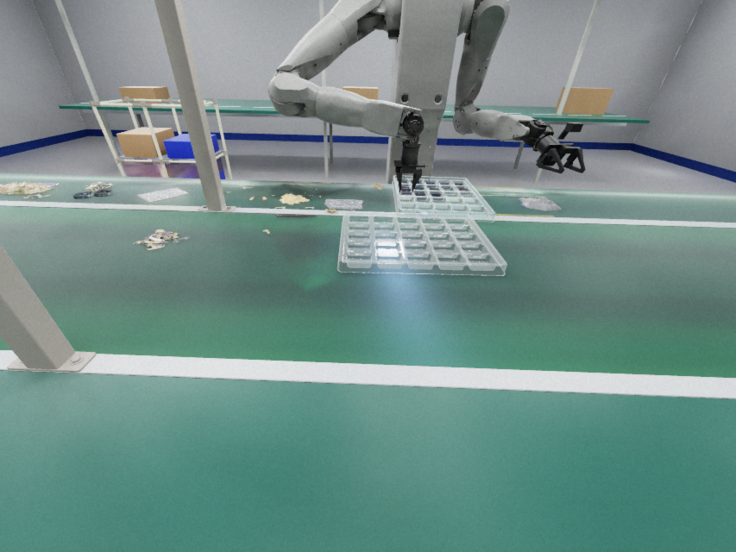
Measured from the camera, the clear tray near (397,250) sits behind the spot at pixel (628,544) by 486 millimetres.
Measured from the camera, the spot at pixel (471,46) sits behind the spot at pixel (101,507) by 850 millimetres.
Measured from the camera, the spot at pixel (712,521) is 345 millimetres away.
